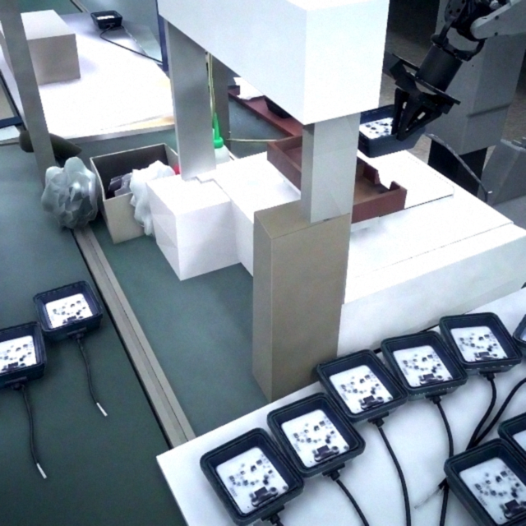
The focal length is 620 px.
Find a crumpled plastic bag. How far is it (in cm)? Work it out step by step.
Pixel: (58, 196)
Opposite edges: (69, 157), (69, 227)
Size in the image = 227 - 157 = 70 px
Actual size ~ 15.7 cm
Distance = focal length * actual size / size in the image = 620 * 15.7 / 70 = 139.1 cm
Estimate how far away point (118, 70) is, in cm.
215.6
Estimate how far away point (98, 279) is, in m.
1.240
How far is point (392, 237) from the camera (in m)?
1.087
